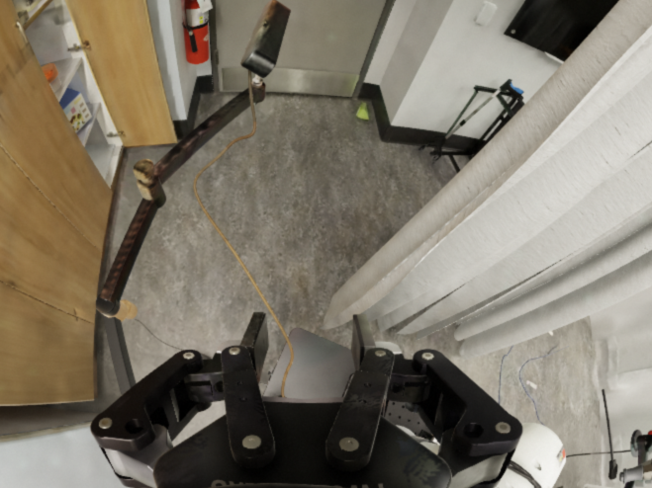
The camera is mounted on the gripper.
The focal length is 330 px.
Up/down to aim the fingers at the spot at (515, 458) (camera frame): down
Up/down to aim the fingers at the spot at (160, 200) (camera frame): up
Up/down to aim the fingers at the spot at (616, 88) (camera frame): up
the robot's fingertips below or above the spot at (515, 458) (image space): above
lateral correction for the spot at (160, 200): left
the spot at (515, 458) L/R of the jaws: right
